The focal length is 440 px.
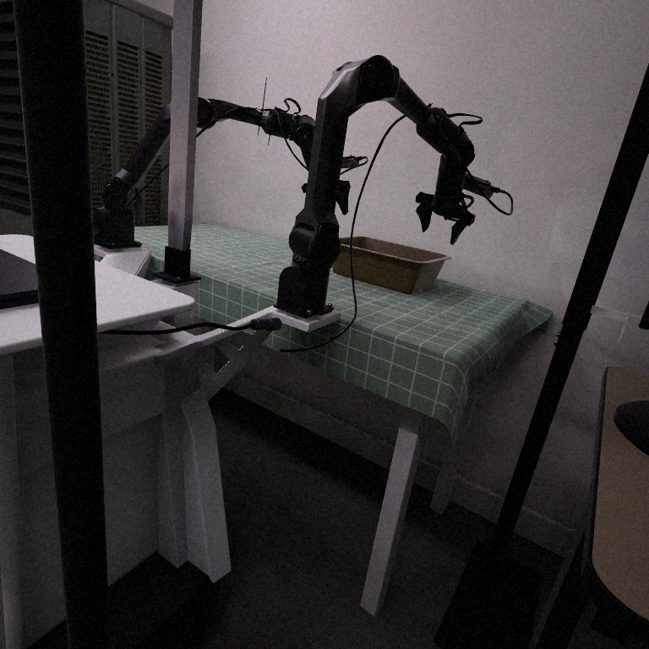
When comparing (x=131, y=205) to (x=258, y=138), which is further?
(x=258, y=138)

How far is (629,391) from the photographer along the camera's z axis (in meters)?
0.688

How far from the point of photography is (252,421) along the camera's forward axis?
1.792m

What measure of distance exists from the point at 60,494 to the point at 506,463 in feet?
4.548

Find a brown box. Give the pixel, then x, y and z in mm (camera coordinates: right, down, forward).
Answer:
[399,259], at (183, -160, 1077)

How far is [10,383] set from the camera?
55.4cm

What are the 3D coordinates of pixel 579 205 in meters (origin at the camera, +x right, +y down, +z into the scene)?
(0.654, -0.305, 1.128)

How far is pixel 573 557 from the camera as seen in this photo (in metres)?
0.530

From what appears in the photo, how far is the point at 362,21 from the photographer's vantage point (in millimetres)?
1333

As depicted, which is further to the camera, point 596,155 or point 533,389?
point 533,389

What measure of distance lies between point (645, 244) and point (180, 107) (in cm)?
110.0

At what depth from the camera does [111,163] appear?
60.43 inches

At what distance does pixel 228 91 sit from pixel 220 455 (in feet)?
4.429

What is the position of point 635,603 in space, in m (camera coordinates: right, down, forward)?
(0.224, 0.201, 0.316)

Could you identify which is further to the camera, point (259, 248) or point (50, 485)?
point (259, 248)

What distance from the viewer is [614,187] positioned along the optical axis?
79.3 centimetres

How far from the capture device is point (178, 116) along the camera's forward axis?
82.8cm

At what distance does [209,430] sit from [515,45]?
47.48 inches
